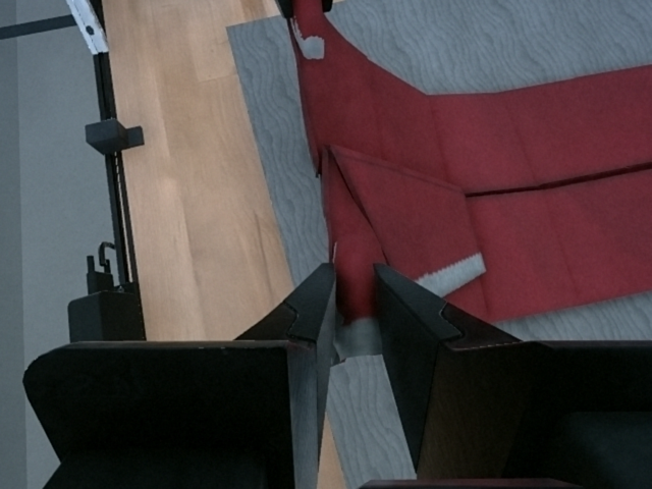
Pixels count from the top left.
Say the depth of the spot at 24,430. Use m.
about 1.020 metres
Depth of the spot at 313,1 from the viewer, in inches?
about 4.9 inches
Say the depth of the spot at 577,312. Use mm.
about 227 millimetres
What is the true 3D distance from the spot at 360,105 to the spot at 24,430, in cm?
about 145.3 centimetres
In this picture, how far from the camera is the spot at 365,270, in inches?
about 3.7 inches
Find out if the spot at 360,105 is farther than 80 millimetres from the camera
yes
